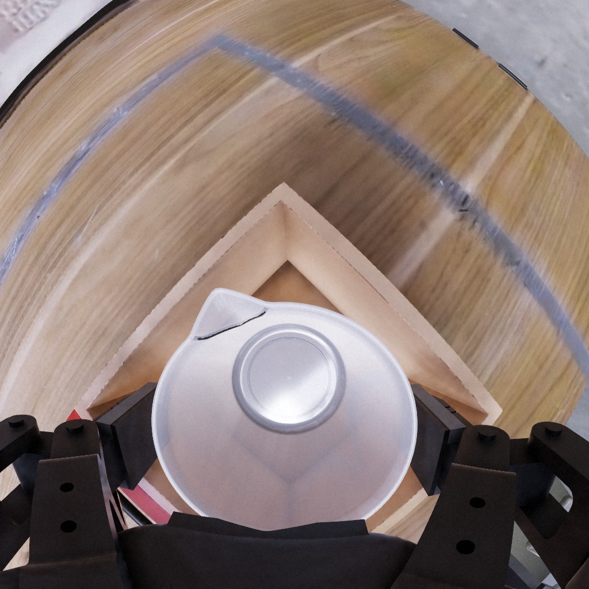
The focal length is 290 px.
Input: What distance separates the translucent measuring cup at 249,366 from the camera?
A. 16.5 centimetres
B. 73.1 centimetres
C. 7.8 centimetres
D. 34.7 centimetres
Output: A
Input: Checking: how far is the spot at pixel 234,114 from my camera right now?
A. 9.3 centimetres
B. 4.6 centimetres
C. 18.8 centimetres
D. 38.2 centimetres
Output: C
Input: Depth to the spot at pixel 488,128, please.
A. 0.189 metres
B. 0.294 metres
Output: A
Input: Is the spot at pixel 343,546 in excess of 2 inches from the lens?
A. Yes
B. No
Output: B
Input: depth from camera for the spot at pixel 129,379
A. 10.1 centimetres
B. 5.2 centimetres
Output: A
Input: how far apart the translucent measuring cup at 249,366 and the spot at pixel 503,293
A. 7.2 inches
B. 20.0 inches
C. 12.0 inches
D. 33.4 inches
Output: A
